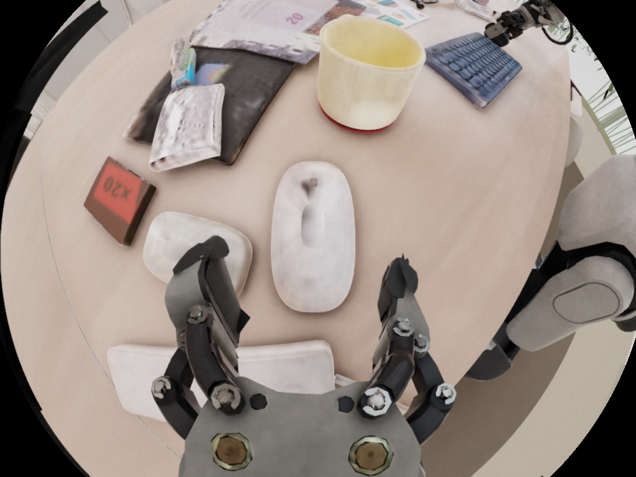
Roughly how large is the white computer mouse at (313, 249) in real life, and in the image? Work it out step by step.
Physical size ≈ 12.6 cm
Opposite edges: (313, 161), (313, 312)
Size in the image = 312 - 161 = 151 px
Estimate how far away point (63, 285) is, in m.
0.183
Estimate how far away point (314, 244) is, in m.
0.161
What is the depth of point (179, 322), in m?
0.079
